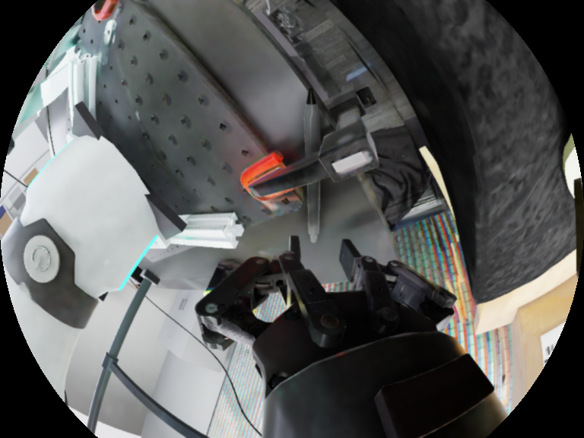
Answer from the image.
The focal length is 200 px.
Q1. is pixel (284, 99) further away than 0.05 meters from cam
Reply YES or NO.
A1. YES

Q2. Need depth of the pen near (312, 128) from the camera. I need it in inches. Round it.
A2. 5 inches

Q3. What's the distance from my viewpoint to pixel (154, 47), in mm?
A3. 81 millimeters

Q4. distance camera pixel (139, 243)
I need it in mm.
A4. 155 millimeters

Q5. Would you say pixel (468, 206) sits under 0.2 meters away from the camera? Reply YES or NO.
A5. YES

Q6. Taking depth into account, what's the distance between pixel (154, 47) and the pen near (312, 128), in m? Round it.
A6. 0.13 meters

